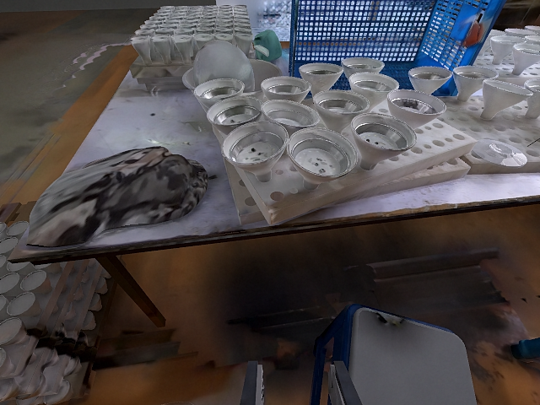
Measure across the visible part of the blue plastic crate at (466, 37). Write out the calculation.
Physical size ≈ 61.4 cm
Edge pixels: (289, 45), (483, 45)
Size in pixels = 483 − 289 = 194 px
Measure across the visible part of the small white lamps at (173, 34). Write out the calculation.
Physical size ≈ 39.6 cm
Edge pixels: (130, 36), (251, 32)
Size in pixels = √((251 − 130)² + (36 − 32)²) = 121 px
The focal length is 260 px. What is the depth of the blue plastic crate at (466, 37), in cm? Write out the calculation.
Distance = focal length × physical size / size in pixels = 260 × 61.4 / 194 = 82.3 cm
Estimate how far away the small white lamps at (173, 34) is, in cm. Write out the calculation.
Distance = focal length × physical size / size in pixels = 260 × 39.6 / 121 = 85.1 cm
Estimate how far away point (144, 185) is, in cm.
48.5
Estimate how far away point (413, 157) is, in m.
0.556
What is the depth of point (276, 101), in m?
0.539
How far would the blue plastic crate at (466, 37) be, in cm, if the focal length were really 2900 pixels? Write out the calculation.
Distance = focal length × physical size / size in pixels = 2900 × 61.4 / 194 = 917.8 cm
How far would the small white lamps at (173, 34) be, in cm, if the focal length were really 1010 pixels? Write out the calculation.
Distance = focal length × physical size / size in pixels = 1010 × 39.6 / 121 = 330.5 cm
